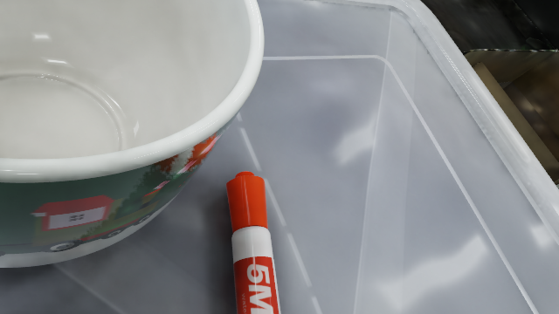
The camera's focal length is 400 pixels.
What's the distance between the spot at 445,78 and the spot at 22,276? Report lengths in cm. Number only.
30.7
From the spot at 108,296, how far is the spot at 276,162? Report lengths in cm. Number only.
10.5
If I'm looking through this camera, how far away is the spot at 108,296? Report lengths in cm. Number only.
14.5
